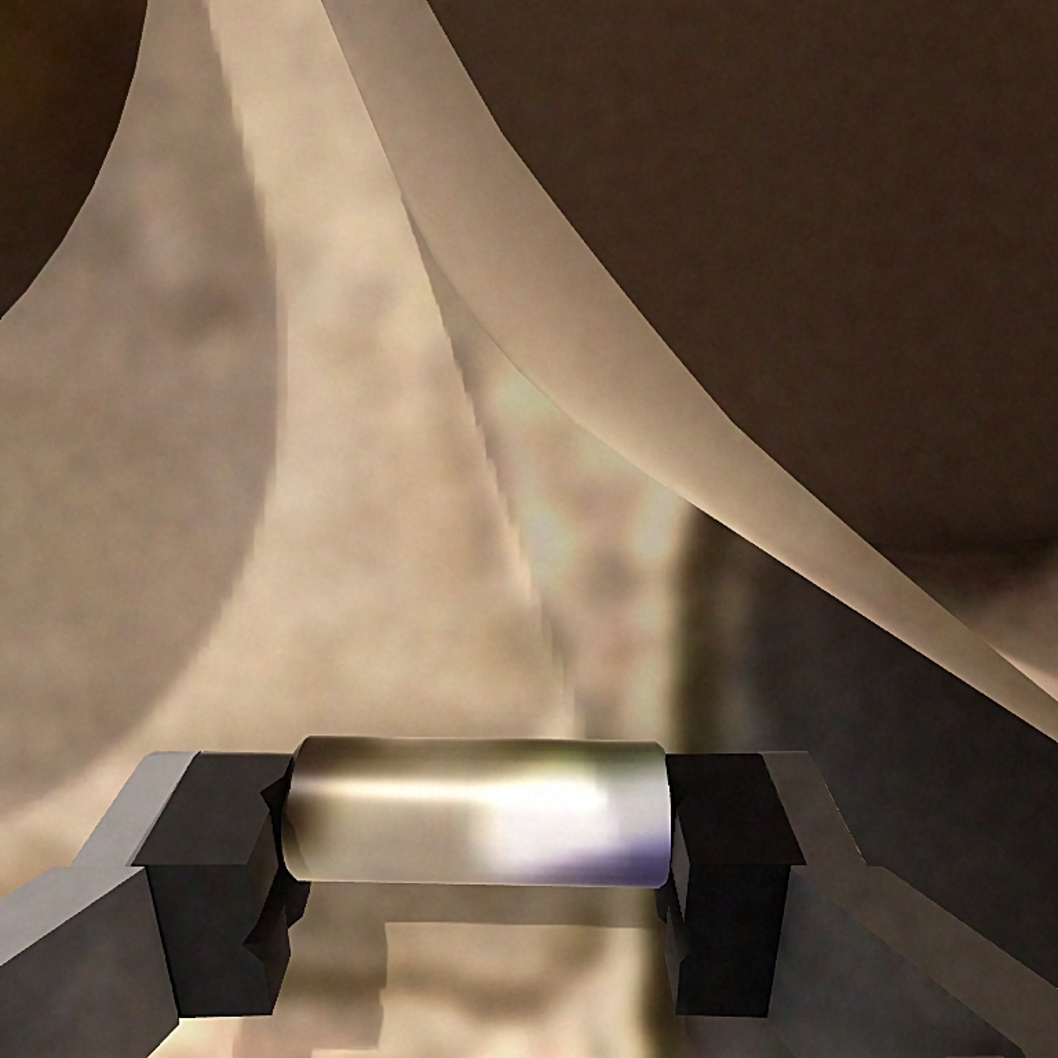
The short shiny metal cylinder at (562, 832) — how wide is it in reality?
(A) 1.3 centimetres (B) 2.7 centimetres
(A) 1.3 centimetres
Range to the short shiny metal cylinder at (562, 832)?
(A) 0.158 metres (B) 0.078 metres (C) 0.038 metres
(B) 0.078 metres
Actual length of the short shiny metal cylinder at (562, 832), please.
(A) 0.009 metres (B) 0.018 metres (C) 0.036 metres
(C) 0.036 metres
